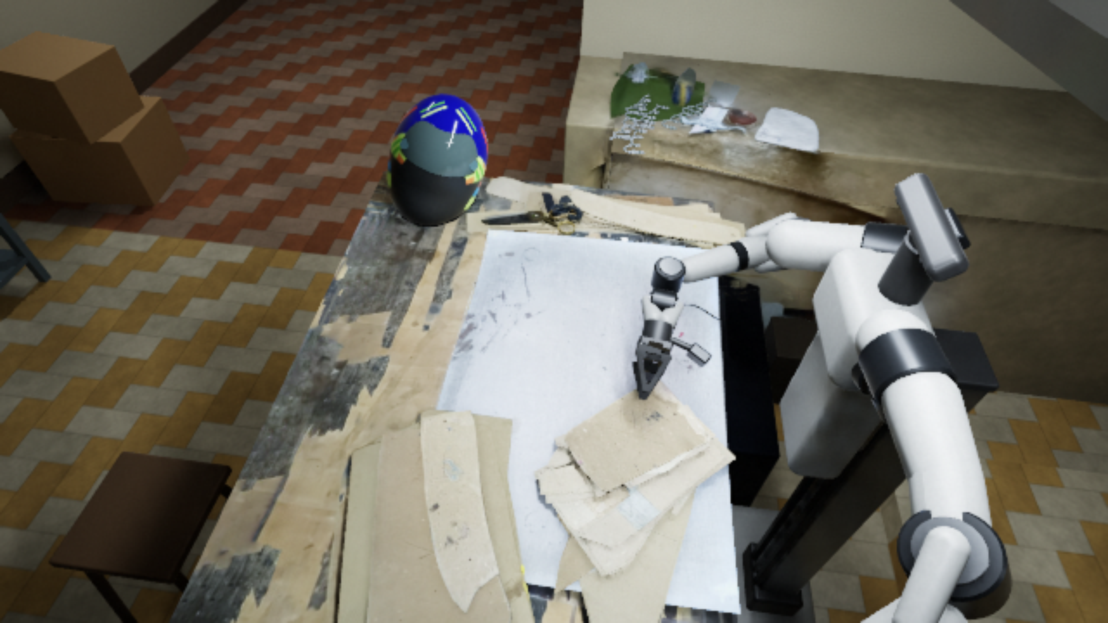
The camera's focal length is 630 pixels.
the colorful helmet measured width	0.8 ft
